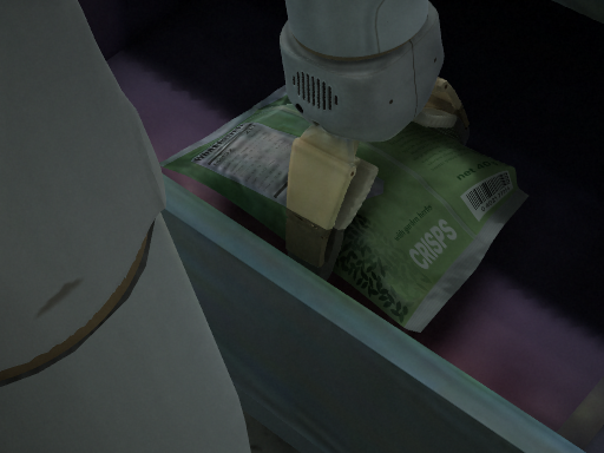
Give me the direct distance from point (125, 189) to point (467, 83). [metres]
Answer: 0.609 metres
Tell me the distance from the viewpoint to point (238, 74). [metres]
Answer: 0.953 metres
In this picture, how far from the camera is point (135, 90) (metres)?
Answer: 0.948 metres
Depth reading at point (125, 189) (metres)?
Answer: 0.360 metres
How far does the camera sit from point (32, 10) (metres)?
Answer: 0.296 metres
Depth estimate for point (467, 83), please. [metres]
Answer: 0.932 metres
